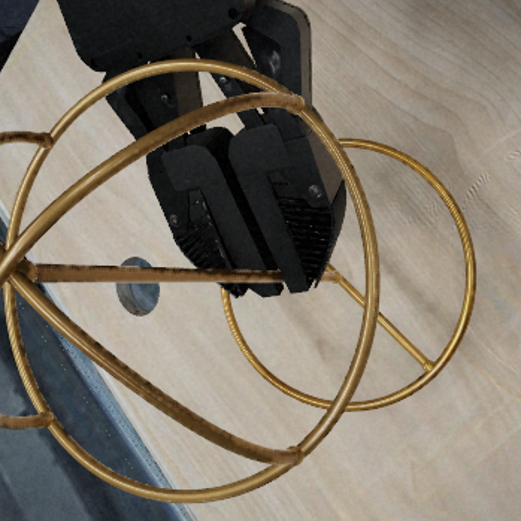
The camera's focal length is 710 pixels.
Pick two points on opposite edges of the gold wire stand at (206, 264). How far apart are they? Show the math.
Physical span ~ 15.6 cm
Opposite edges: (101, 478), (292, 92)
Apparent span = sqrt((292 - 101)**2 + (478 - 92)**2) = 431 px
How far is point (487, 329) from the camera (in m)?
0.418
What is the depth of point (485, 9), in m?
0.404
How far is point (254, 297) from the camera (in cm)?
51.2
